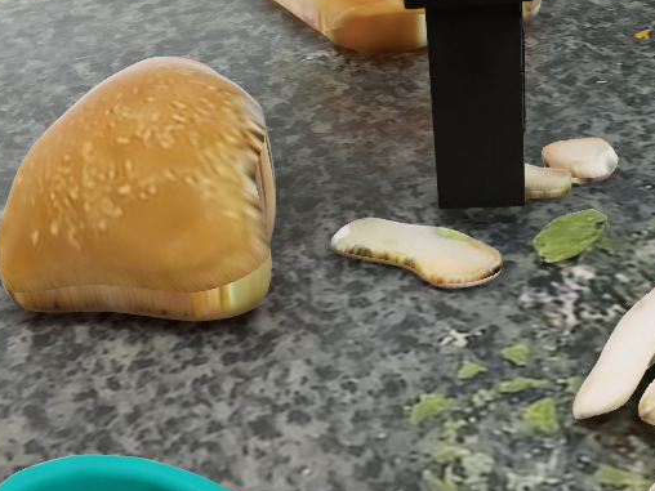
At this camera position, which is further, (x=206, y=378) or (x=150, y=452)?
(x=206, y=378)

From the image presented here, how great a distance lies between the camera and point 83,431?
0.355 meters

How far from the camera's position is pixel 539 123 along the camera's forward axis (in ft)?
1.635

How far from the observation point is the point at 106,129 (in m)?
0.390

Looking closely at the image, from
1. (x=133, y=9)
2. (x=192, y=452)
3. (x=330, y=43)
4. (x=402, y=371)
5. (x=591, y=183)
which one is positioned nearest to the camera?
(x=192, y=452)

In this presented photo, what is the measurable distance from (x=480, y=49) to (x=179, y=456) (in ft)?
0.520

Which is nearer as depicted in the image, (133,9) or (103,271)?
(103,271)

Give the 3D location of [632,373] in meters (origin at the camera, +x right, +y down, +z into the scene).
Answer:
(0.078, 0.033, 0.330)

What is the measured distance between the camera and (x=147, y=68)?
0.413m

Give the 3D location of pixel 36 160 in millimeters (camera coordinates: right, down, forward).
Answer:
(-93, -27, 401)

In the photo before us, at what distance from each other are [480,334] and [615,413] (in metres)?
0.052

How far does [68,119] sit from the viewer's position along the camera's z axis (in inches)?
15.82

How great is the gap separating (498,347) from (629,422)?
4.9 cm

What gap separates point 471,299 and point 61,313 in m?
0.133

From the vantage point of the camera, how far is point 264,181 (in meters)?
0.399

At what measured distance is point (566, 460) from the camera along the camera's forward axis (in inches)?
12.81

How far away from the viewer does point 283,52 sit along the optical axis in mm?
592
